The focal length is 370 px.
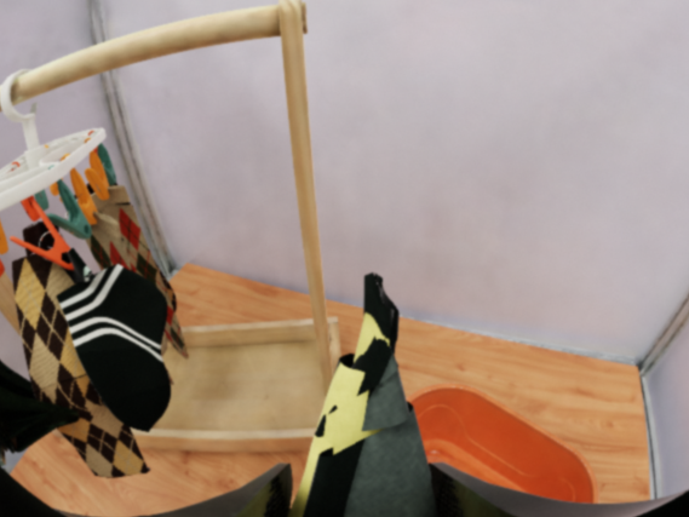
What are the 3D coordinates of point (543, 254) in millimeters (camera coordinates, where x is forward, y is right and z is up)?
(575, 340, 7)

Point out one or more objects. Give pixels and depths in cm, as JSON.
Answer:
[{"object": "wooden rack", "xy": [227, 374], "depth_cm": 64.2}, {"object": "black sock", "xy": [118, 312], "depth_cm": 25.8}, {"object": "white hanger", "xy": [9, 185], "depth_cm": 22.9}]

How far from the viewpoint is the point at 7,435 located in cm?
20.2

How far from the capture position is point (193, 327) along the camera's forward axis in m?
0.670

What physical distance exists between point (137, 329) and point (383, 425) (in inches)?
10.09

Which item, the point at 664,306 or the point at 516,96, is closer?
the point at 516,96

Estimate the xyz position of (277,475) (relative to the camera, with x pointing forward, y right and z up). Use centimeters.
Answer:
(9.2, -1.9, -6.2)

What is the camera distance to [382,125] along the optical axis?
1.767 ft

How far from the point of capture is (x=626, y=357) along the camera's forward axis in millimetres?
626

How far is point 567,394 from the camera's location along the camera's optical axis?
57.4 centimetres

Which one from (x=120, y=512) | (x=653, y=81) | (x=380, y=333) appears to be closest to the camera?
(x=380, y=333)

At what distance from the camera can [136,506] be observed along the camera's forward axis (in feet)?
1.427

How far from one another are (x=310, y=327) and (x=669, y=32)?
760 millimetres

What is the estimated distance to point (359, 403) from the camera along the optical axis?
8.5 centimetres

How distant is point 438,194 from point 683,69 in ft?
1.448

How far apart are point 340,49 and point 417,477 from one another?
53.8 cm

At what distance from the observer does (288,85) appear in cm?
28.0
